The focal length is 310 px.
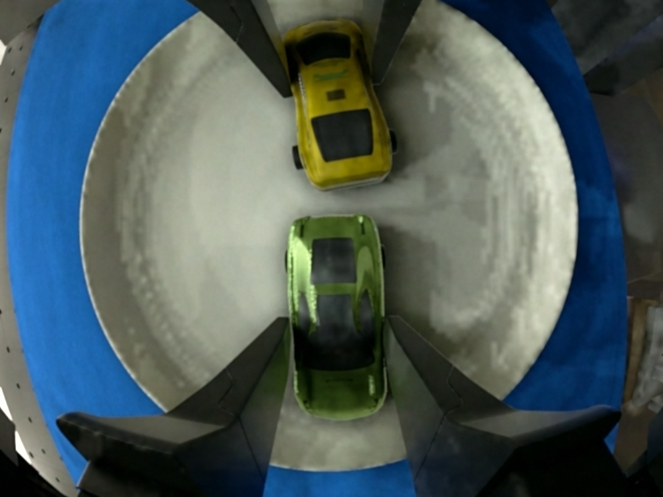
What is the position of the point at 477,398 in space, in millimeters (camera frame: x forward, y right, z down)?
(60, 33, 34)

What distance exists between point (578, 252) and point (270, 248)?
14.0cm

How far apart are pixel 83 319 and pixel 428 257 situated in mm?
175

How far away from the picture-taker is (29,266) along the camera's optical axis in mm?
132

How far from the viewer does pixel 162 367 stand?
0.11 meters

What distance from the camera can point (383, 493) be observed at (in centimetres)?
12.0

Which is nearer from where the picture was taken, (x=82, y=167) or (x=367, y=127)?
(x=367, y=127)

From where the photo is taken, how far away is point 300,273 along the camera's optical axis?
0.10m

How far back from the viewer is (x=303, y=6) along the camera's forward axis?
11.0cm

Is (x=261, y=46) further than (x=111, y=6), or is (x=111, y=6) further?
(x=111, y=6)

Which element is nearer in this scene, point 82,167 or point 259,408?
point 259,408

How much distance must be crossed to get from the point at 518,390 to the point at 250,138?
0.539 ft

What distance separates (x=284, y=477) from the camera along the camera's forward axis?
123 millimetres

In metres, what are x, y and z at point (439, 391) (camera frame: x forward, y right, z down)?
(0.064, 0.025, 0.033)

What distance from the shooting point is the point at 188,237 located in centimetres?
12.2

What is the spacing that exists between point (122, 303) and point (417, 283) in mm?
123

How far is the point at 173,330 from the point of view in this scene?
120mm
